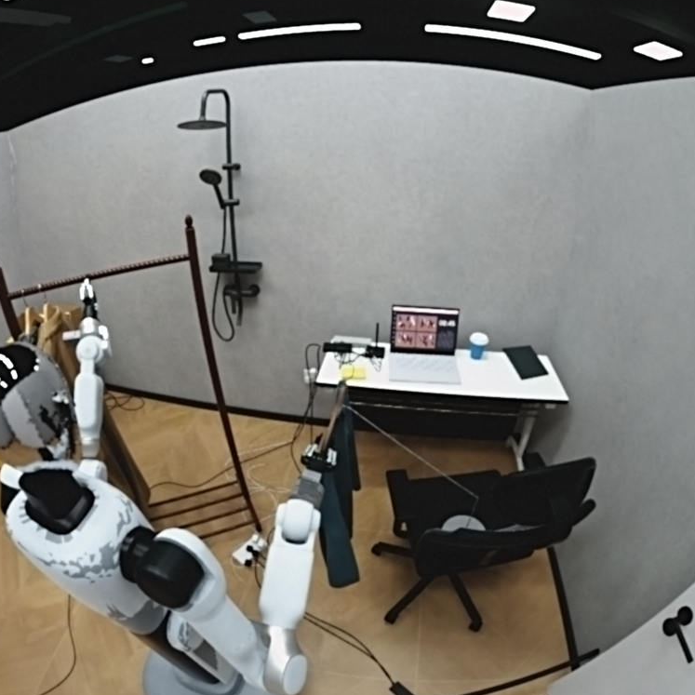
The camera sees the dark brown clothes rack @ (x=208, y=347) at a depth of 1.47 m.
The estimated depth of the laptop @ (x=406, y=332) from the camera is 1.93 m.
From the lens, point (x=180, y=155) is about 1.85 m away.
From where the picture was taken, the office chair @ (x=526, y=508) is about 0.84 m away.
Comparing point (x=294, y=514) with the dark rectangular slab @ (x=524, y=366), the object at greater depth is the dark rectangular slab @ (x=524, y=366).
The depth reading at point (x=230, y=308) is 2.29 m.
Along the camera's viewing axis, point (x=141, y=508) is 1.57 m out.
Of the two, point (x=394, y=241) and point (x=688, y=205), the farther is point (x=394, y=241).
